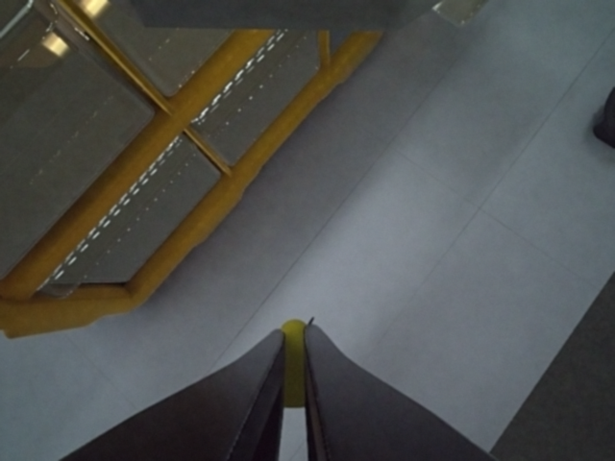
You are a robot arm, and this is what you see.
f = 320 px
### What's the distance from my viewpoint to the spot at (279,142)? Roughly is fine. Tell me briefly.
Around 10 in.

### What distance separates the spot at (544,2) from the camera? Roughly is fine. Tell me briefly.
Close to 11 in.

### What's the distance to the spot at (609,106) from the camera position? Roughly is fine. Tell me briefly.
9 in, roughly.

### how about the spot at (455,359), is it farther than 20 in from the camera
(yes/no)
No.

### What distance separates the spot at (338,65) from the camera? Roughly is fine. Answer in a sentence.
It's 10 in away.

